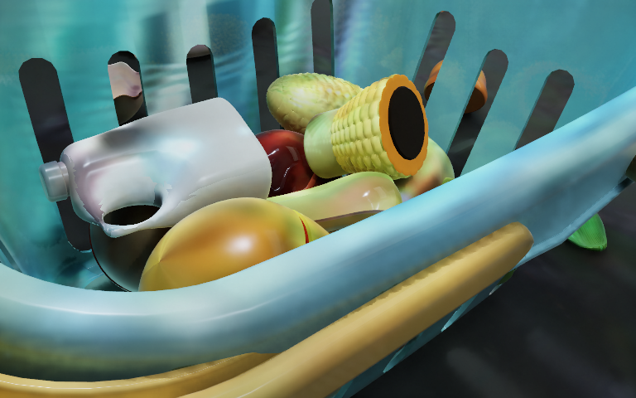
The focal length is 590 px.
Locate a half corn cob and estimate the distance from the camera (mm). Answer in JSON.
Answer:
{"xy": [396, 112], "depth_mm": 223}

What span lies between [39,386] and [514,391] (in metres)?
0.19

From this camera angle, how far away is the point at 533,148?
11.9 centimetres

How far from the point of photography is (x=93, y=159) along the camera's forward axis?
0.18 metres

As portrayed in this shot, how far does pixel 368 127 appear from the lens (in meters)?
0.22

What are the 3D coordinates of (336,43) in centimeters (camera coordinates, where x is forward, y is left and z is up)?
(28.8, -0.9, 7.6)

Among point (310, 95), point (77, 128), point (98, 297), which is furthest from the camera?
point (310, 95)

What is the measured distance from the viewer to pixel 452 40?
0.27 m

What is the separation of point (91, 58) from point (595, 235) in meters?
0.24

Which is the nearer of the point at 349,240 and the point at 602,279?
the point at 349,240

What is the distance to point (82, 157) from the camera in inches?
7.03

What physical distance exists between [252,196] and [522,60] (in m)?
0.13

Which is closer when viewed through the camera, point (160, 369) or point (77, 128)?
point (160, 369)

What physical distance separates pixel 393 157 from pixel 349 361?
139 mm

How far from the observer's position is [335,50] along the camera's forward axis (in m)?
0.29

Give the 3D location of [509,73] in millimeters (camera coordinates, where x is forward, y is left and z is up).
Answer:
(253, -82, 54)

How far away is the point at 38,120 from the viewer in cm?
33.0

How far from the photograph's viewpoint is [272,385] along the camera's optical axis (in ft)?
0.26
